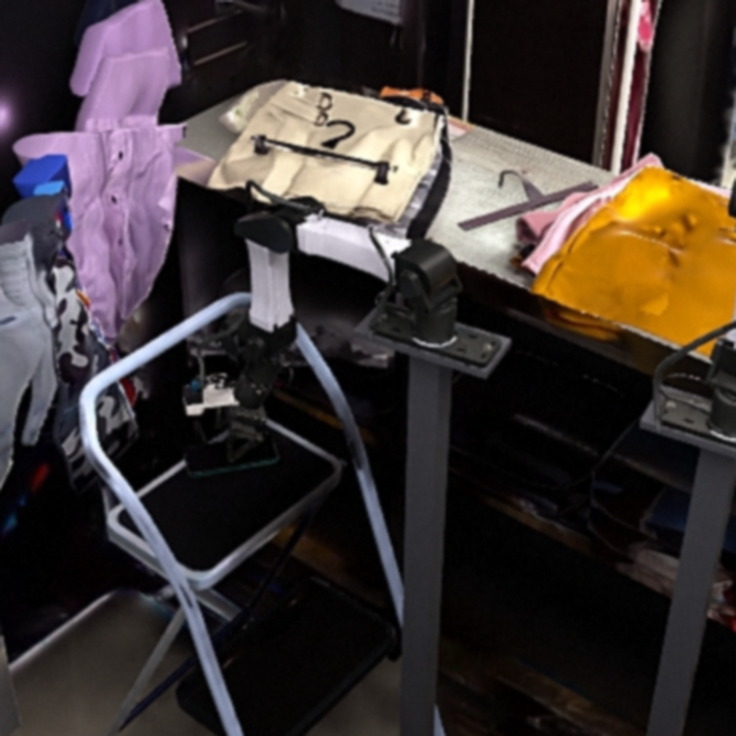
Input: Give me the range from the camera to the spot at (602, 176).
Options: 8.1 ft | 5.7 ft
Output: 8.1 ft
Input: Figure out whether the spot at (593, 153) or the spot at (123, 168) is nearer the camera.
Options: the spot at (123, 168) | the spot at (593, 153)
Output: the spot at (123, 168)
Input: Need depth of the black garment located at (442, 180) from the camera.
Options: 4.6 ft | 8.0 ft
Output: 8.0 ft
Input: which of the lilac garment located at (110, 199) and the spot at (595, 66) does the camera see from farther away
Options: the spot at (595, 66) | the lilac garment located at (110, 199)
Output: the spot at (595, 66)
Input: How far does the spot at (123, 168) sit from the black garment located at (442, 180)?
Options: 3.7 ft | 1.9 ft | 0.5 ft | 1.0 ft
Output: 1.9 ft
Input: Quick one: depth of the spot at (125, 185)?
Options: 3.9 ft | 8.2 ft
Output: 8.2 ft
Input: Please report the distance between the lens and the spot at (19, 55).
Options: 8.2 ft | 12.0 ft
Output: 8.2 ft
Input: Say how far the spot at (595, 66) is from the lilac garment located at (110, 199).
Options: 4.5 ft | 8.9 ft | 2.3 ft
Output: 4.5 ft
